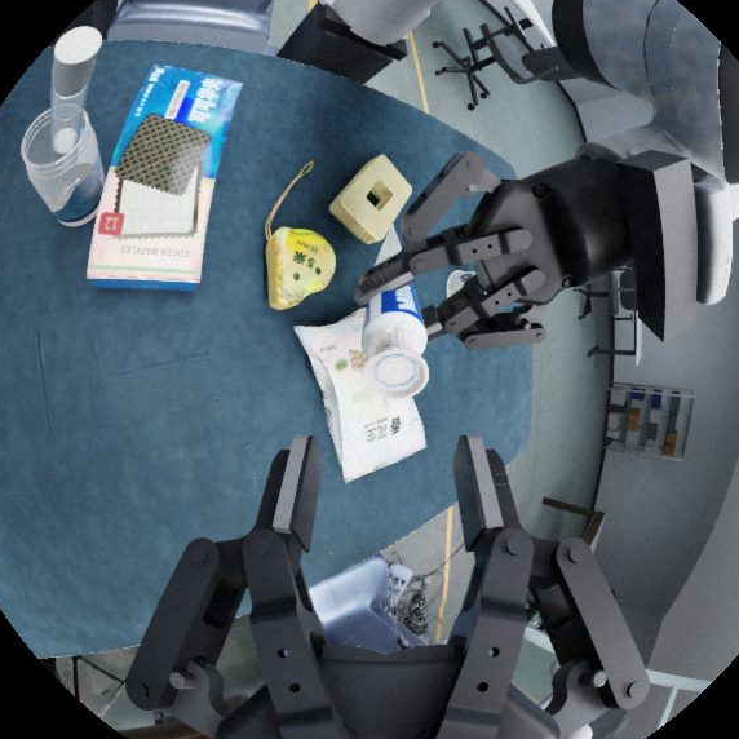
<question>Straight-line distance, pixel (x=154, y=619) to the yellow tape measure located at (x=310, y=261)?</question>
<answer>Estimated: 295 millimetres.</answer>
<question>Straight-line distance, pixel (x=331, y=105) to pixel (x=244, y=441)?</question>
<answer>Estimated: 431 millimetres.</answer>
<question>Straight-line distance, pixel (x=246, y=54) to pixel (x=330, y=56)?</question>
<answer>Estimated: 196 millimetres.</answer>
